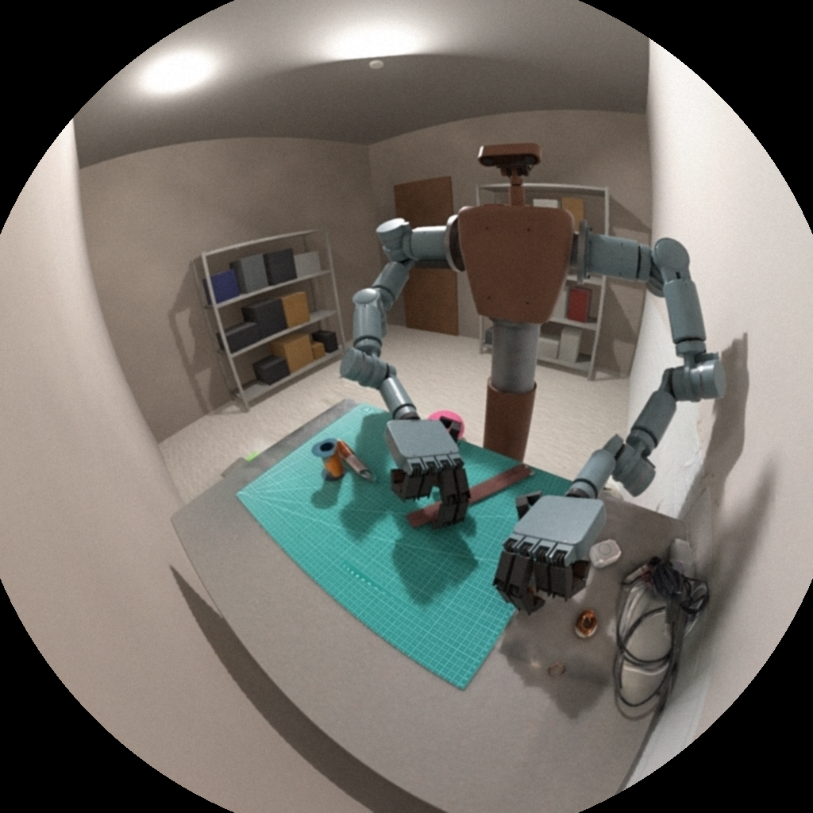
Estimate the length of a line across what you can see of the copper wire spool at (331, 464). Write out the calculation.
Actual size ≈ 9.0 cm
Opposite edges: (322, 441), (338, 480)
Apparent size = sqrt((338 - 322)^2 + (480 - 441)^2) = 42 px
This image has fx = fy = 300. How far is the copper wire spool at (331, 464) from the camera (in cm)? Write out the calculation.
Depth = focal length * actual size / apparent size = 300 * 9.0 / 42 = 64.3 cm
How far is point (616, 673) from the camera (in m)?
0.22
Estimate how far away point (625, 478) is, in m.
0.42
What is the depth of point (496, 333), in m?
0.79
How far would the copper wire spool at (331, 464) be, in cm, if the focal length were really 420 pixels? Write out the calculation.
Depth = focal length * actual size / apparent size = 420 * 9.0 / 42 = 90.0 cm
